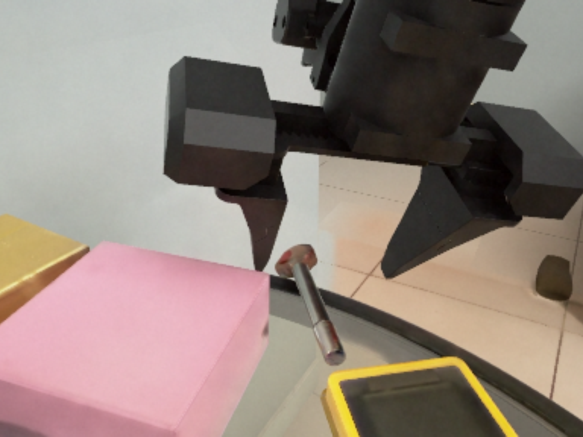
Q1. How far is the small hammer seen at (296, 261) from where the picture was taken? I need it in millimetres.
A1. 326mm

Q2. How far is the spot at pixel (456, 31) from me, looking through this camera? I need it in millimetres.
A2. 173mm

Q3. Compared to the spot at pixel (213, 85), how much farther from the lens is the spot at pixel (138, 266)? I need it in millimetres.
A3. 58mm

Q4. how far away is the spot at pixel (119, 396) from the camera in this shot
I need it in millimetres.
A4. 181mm

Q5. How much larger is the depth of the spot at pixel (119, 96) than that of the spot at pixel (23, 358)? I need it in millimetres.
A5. 359mm

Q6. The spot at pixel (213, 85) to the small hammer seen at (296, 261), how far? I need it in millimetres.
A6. 153mm

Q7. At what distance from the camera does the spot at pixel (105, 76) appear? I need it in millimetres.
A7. 534mm

